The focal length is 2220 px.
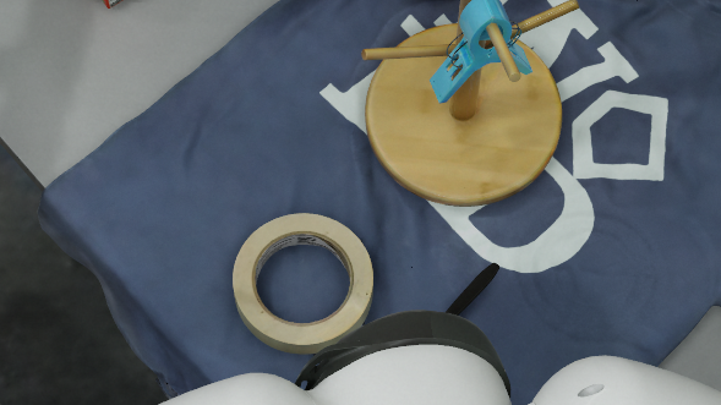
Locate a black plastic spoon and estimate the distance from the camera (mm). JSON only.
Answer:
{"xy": [492, 269], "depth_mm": 1802}

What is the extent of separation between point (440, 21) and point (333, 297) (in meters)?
0.27

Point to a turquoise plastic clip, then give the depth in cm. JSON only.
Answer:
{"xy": [444, 88], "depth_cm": 171.4}

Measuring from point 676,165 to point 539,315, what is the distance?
6.92 inches

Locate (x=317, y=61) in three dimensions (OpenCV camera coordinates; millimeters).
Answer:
(-36, -118, 1872)

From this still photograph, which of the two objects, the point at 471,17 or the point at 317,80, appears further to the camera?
the point at 317,80

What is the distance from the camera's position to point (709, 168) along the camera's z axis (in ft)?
6.04

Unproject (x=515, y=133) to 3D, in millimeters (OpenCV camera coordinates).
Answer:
(128, -57, 1836)

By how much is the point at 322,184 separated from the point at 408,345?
0.62 metres

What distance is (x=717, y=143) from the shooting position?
72.81 inches

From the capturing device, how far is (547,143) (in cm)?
183.3

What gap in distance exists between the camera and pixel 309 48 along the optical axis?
1877mm

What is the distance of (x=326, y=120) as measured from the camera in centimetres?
185.5

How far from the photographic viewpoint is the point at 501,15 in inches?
64.17

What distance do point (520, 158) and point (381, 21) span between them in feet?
0.57

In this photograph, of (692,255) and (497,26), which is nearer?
(497,26)

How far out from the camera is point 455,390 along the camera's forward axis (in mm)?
1199

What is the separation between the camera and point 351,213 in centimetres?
181.9
